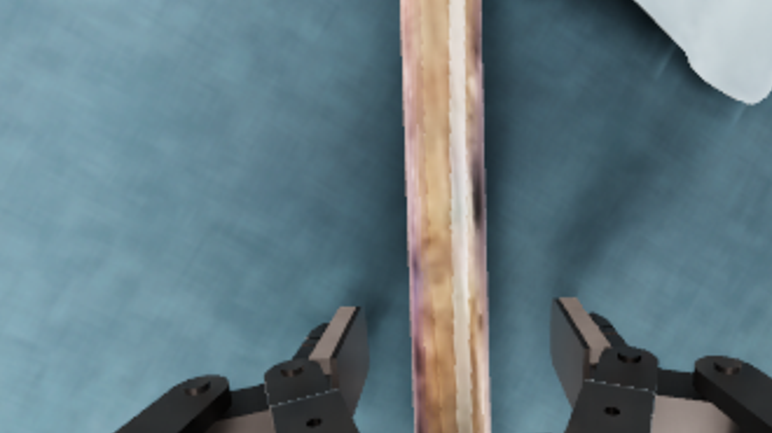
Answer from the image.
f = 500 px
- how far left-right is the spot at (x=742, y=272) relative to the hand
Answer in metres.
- 0.104 m right, roughly.
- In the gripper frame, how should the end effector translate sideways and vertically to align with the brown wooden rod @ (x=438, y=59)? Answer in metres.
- Go 0.006 m left and 0.079 m up.
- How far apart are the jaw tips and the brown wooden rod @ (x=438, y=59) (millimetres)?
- The gap is 80 mm.
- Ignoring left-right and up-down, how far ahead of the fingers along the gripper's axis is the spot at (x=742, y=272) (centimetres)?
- Around 3.3 cm to go.
